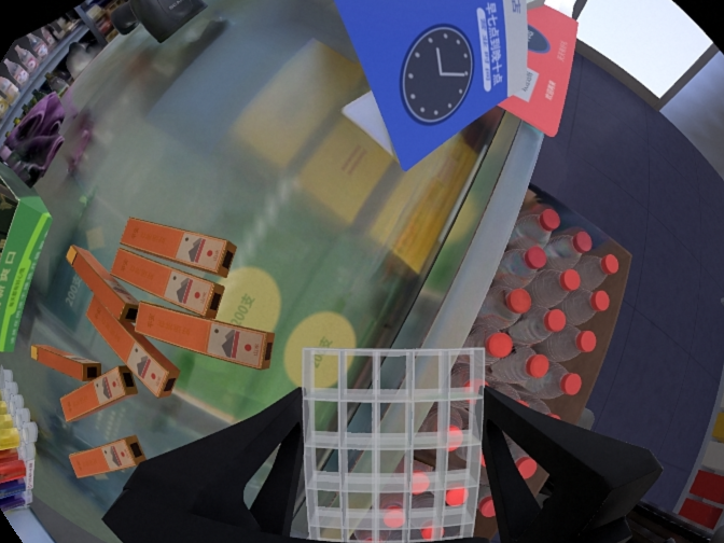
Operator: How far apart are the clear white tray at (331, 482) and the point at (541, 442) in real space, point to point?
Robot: roughly 86 mm
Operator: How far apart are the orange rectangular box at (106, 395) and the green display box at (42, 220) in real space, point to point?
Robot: roughly 176 mm
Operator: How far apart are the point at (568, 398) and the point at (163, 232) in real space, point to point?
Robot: roughly 503 mm
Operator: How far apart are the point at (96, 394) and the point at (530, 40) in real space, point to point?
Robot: roughly 417 mm
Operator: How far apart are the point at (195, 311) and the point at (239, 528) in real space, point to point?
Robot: roughly 117 mm
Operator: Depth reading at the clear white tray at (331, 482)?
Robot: The clear white tray at (331, 482) sits about 104 mm away.
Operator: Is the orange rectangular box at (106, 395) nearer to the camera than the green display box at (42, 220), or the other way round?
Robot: The orange rectangular box sits closer.
